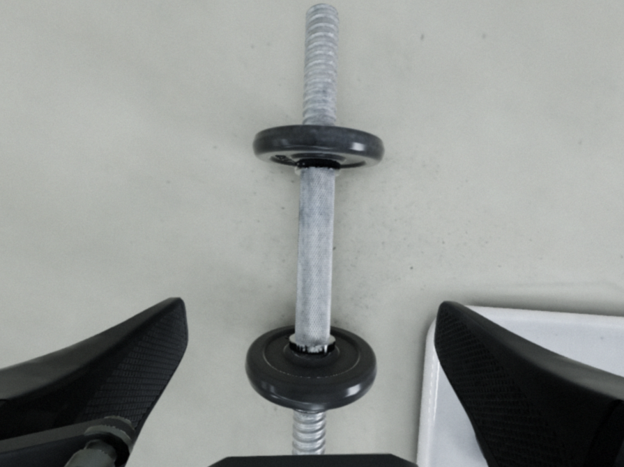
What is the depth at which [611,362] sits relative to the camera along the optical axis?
0.871ft

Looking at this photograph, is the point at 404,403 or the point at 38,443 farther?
the point at 404,403

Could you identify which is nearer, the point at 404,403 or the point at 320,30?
the point at 320,30

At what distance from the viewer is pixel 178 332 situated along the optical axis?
11.3cm

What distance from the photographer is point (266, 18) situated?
274 millimetres

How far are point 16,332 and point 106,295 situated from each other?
0.082 m

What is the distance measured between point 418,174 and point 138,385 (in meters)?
0.253

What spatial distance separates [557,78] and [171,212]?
0.363m

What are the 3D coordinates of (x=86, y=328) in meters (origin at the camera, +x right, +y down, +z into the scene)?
(-0.194, 0.083, 0.263)

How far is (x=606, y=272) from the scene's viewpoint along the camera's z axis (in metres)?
0.272

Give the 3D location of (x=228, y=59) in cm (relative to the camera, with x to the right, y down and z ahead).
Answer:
(-7.2, -15.1, 27.2)

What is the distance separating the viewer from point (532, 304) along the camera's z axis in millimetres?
270

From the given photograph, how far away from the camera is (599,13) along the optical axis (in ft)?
0.915

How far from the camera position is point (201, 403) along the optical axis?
0.861 ft

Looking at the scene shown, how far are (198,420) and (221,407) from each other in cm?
2.2

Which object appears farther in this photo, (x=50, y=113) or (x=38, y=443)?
(x=50, y=113)

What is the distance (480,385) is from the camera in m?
0.091
